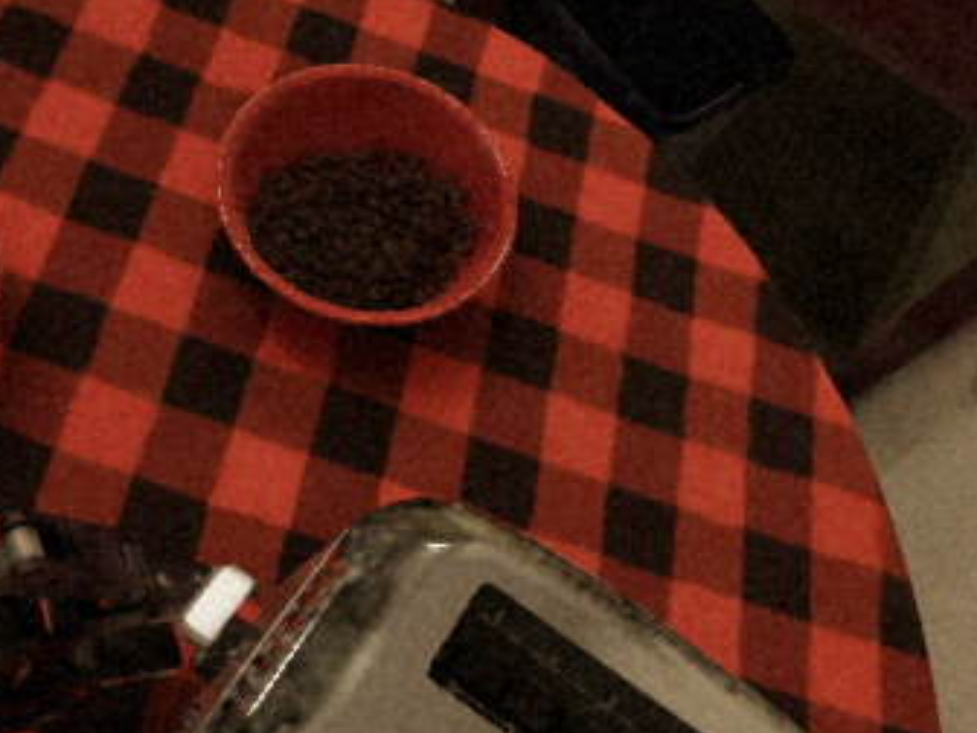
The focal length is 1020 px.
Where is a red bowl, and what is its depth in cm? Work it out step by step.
Pixel: (260, 126)
Edge pixels: (215, 194), (517, 194)
Span in the image = 517 - 215 = 302 px
Actual span ≈ 16.2 cm
Depth = focal length × actual span / span in the image = 1020 × 16.2 / 302 = 54.7 cm
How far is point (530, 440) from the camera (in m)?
0.560
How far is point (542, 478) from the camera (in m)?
0.551
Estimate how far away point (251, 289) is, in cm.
56.2
